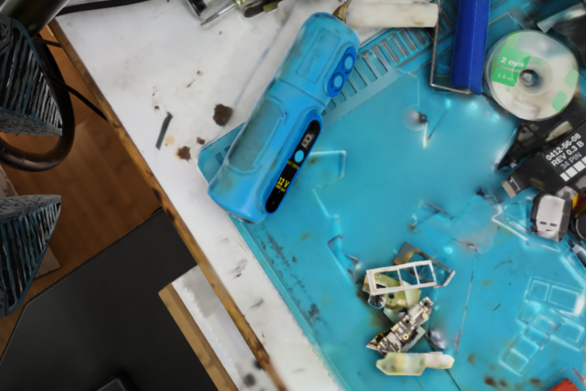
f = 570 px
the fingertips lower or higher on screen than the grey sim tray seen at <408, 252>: Higher
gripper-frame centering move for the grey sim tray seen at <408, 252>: Right by 5.7 inches, down by 2.1 inches
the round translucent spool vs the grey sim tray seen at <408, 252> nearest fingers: The grey sim tray
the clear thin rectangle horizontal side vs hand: Right
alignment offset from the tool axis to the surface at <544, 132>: Right by 8.7 inches, up by 0.7 inches
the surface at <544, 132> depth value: 12.9 inches
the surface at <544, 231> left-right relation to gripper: Right
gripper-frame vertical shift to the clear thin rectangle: Up by 3.5 inches
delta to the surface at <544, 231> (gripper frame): Right by 8.7 inches, down by 1.5 inches, forward by 6.1 inches
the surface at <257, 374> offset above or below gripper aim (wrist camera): Down by 5.7 inches
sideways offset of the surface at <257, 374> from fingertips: Right by 2.0 inches
